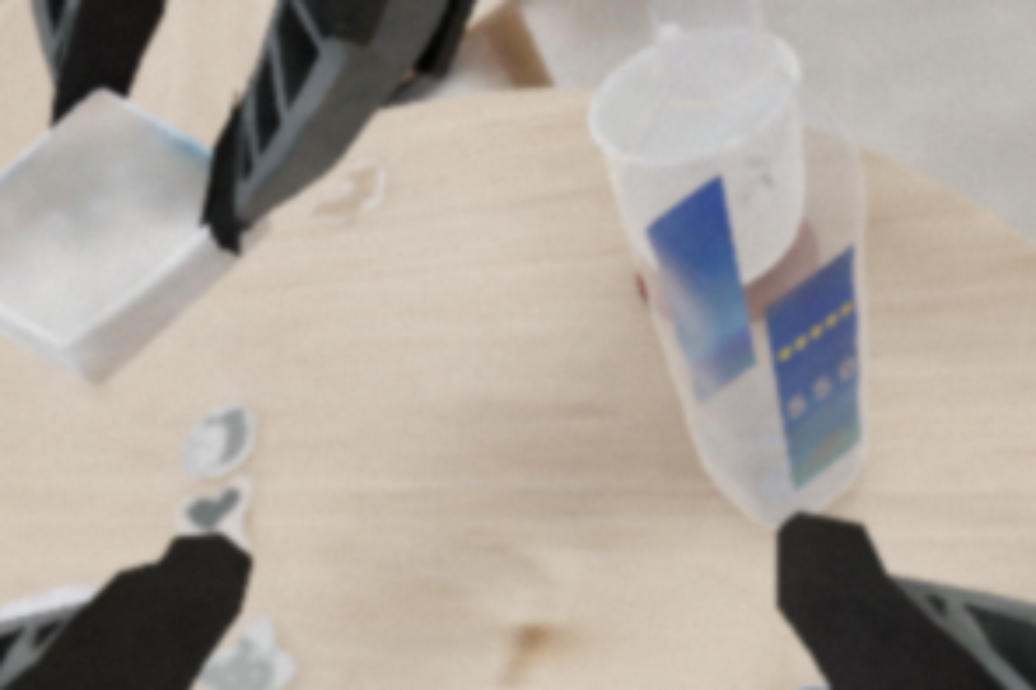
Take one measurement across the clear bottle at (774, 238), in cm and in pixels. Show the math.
Real size ≈ 6.8 cm
Opposite edges: (644, 282), (864, 209)
Apparent size = √((864 − 644)² + (282 − 209)²) = 232 px
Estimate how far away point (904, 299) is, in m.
0.403
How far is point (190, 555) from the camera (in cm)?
10.8
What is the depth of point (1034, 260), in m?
0.392
